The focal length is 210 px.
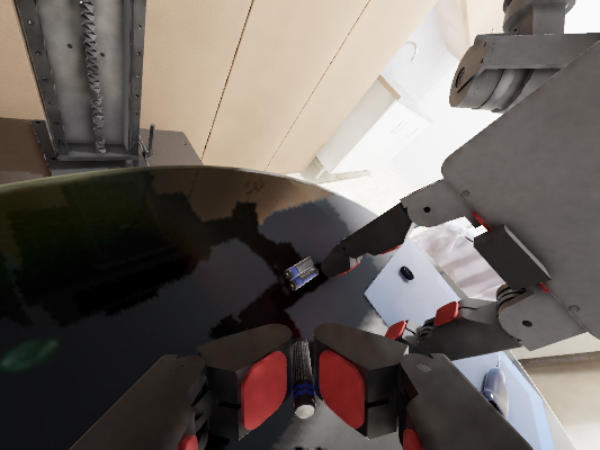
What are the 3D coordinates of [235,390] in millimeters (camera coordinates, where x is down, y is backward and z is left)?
(84, -106, 32)

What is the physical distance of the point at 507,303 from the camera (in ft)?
0.60

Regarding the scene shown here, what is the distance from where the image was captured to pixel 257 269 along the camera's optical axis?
253mm

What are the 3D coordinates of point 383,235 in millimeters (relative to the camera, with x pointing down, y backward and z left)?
(12, -230, -92)

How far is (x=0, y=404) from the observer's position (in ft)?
0.39

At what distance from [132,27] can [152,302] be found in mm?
449

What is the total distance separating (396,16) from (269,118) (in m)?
0.73

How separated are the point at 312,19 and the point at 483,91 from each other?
759 mm

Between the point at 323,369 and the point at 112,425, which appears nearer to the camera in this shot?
the point at 112,425

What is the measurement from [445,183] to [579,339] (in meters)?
1.56

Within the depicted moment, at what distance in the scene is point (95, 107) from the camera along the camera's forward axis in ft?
1.33

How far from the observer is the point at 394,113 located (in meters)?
1.44

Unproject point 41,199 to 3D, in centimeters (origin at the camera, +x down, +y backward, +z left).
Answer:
(-2.1, -17.7, 21.7)

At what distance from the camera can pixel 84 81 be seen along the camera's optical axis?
15.38 inches

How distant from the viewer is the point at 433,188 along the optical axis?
189 mm

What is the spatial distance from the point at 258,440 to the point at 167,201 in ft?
0.79

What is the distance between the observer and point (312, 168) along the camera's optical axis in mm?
1983

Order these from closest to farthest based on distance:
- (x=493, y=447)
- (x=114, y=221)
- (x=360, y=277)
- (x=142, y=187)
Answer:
1. (x=493, y=447)
2. (x=114, y=221)
3. (x=142, y=187)
4. (x=360, y=277)

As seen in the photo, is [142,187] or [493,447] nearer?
[493,447]

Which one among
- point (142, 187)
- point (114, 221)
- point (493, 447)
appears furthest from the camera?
point (142, 187)

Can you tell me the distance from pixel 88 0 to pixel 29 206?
33.7 cm

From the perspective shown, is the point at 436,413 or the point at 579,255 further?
the point at 579,255

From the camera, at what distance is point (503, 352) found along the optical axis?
49.0 cm
